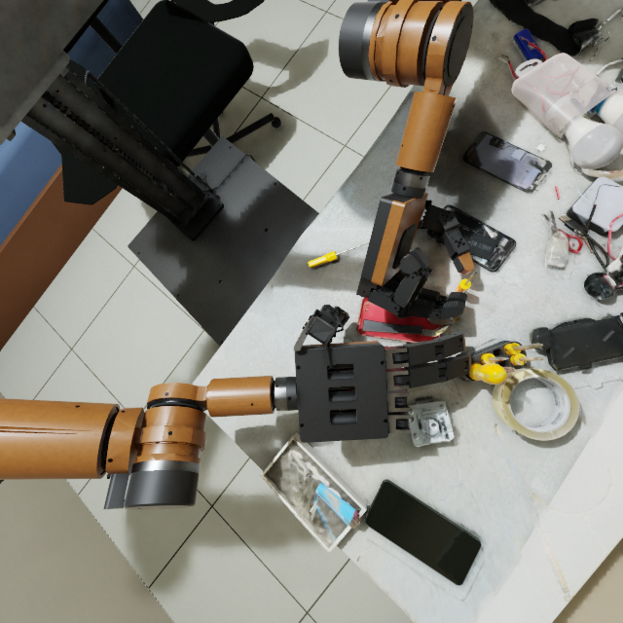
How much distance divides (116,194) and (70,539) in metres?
1.631

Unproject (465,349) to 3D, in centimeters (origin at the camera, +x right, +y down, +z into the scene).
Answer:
(26.0, 6.5, 56.1)

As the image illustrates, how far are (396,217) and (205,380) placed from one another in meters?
0.475

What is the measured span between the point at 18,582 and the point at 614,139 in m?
2.011

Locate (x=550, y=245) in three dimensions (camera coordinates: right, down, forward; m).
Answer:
(0.390, -0.107, 0.542)

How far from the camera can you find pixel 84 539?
4.650ft

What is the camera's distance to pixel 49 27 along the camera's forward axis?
40.7cm

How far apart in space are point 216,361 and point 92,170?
901 millimetres

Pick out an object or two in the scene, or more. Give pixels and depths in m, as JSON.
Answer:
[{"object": "phone screen assembly", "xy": [509, 164], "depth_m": 0.588}, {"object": "black smartphone", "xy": [432, 526], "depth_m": 0.522}]

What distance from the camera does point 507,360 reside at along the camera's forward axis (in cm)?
50.6

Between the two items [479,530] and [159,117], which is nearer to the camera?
[479,530]

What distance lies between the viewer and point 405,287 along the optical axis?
0.458 m

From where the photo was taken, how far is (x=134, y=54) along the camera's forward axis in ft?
3.911

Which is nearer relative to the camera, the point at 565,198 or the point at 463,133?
the point at 565,198

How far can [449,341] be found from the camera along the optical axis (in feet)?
1.511

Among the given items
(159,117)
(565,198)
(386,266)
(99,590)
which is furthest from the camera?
(99,590)

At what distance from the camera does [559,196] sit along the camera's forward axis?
560 mm

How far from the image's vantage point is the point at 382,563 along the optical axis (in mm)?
541
